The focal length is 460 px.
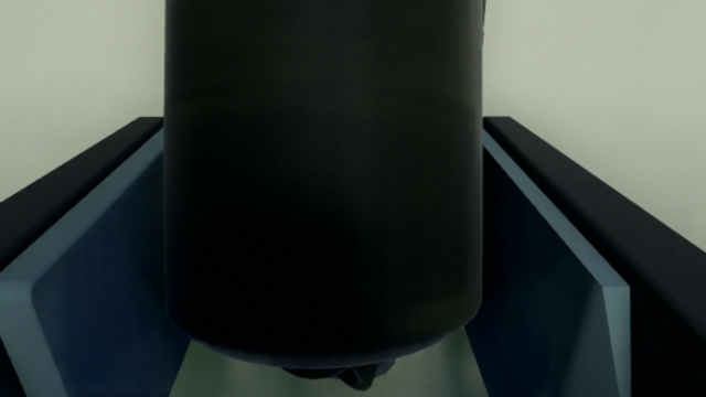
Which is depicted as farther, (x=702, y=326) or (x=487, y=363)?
(x=487, y=363)

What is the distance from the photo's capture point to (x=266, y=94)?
0.040 m

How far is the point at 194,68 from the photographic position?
1.71 inches

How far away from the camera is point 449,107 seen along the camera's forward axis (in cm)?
4.4

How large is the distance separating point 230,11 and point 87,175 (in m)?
0.022

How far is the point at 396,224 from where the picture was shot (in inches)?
1.63

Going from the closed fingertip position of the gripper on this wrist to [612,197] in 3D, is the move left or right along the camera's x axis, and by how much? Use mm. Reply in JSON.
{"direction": "right", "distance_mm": 28}

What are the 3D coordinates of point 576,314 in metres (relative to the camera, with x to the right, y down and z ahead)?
(0.018, 0.009, 0.036)

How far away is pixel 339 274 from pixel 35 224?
0.083 feet

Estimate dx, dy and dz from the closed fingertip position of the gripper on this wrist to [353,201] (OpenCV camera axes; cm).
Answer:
(0.4, -0.2, -3.2)

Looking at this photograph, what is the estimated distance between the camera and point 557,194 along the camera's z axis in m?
0.044

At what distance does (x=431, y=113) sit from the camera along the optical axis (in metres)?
0.043

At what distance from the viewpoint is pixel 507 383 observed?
0.051 meters

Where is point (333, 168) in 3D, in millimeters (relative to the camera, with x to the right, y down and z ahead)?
(-2, -3, 40)

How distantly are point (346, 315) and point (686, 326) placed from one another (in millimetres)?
24

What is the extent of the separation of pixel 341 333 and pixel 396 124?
0.019m

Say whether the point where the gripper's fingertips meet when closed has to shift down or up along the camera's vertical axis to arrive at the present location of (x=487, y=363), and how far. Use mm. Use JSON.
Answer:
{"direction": "down", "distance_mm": 19}

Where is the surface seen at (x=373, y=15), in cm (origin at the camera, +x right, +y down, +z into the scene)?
(0.2, -1.6, 4.0)

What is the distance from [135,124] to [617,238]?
0.058 m

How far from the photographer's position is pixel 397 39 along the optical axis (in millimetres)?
41

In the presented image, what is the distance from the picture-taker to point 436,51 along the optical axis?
43mm

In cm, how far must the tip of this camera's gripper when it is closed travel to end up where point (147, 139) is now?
2.8
